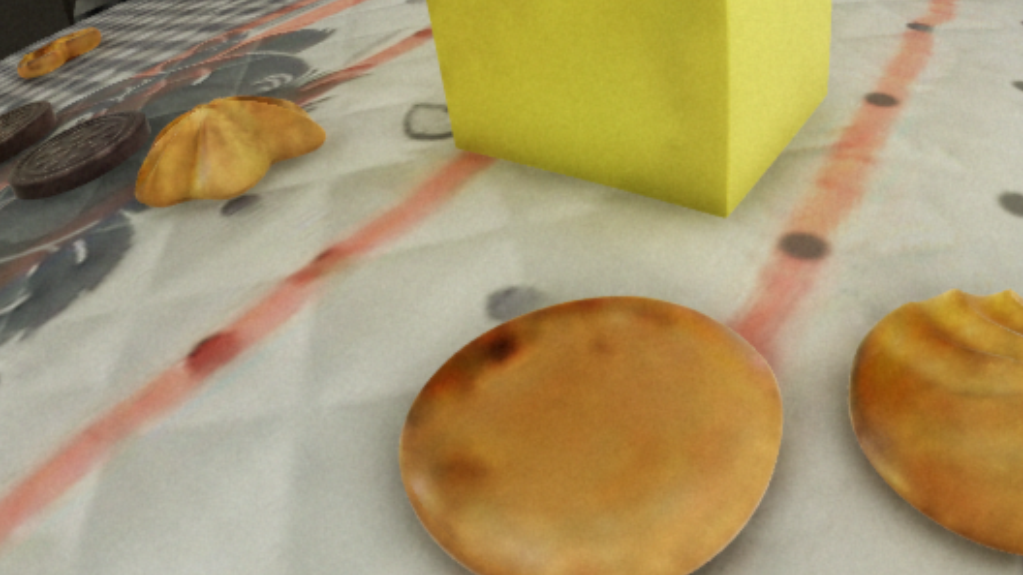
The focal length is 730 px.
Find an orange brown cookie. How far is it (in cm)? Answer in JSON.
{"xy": [518, 490], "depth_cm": 7.0}
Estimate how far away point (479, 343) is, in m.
0.09
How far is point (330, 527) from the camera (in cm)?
7.7
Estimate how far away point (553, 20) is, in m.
0.11
